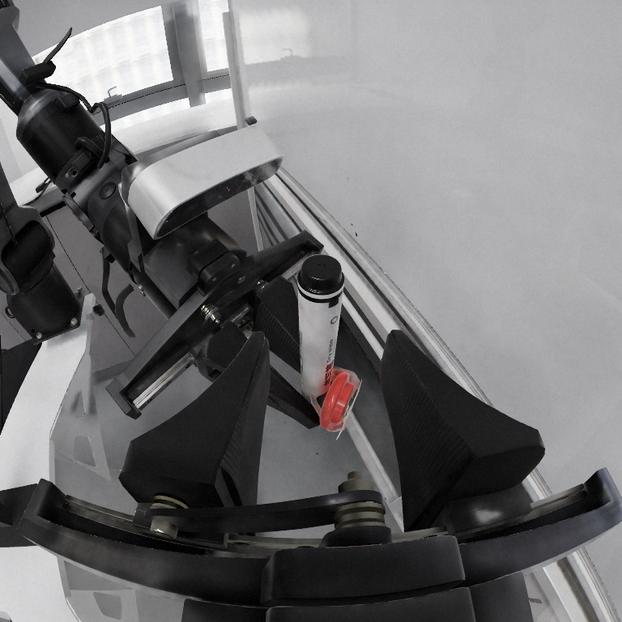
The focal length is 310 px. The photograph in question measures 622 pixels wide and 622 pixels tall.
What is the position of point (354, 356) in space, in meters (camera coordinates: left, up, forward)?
(-0.163, -0.173, 1.161)

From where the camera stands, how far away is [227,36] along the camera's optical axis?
451 mm

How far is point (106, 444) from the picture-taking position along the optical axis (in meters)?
0.92

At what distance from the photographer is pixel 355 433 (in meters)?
0.58

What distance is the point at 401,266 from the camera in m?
0.25

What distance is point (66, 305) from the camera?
342mm

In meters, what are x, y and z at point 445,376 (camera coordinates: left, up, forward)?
(-0.039, -0.019, 0.085)

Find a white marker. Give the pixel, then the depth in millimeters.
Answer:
(313, 302), 99 millimeters

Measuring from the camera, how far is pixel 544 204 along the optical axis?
107 millimetres

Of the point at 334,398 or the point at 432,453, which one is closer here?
the point at 432,453

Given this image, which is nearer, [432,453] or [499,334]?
[432,453]

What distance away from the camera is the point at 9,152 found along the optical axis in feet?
2.45

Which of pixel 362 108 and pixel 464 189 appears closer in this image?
pixel 464 189

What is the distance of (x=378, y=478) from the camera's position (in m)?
0.52

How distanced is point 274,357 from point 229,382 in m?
1.11

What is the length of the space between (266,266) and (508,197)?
141 millimetres

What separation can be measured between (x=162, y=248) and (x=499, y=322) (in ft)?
0.63

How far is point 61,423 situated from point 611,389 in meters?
0.50
